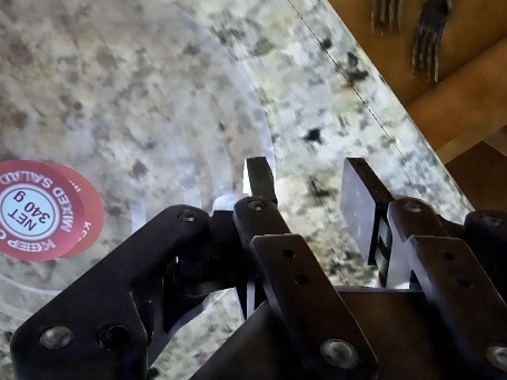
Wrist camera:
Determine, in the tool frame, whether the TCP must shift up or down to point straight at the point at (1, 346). down
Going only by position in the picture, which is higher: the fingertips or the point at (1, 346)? the fingertips
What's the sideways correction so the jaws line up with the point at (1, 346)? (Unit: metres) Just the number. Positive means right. -0.17
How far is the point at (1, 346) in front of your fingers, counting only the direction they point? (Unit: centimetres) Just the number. 7
